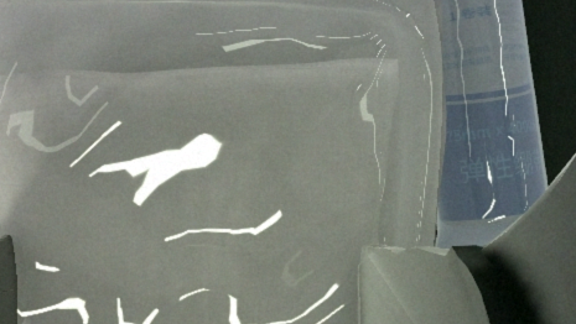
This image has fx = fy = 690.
Ranking the point at column 566, row 83 and the point at column 385, row 292 by distance from the camera, which comes out farther?

The point at column 566, row 83

Which has more distance from the camera: the point at column 558, row 11 or the point at column 9, row 312?

The point at column 558, row 11

Estimate the real-world distance between the point at column 566, row 83 and the point at column 558, row 11. No need to be exact.

2 cm

Work out how far the point at column 413, row 257 is from the camera's viewpoint. No need to be exact.

7 cm

Quick one: depth of the point at column 560, row 157? No need to be exact.

22 cm

Estimate, in the real 3D scene, the distance from the point at column 560, row 157 to the point at column 372, row 272. No need to be exact.

14 cm

How far do you reckon the point at column 9, row 312 is from the point at column 413, row 257? No need to be exact.

8 cm

Is the point at column 372, row 272 nearer than 24 cm to the camera or not?

Yes

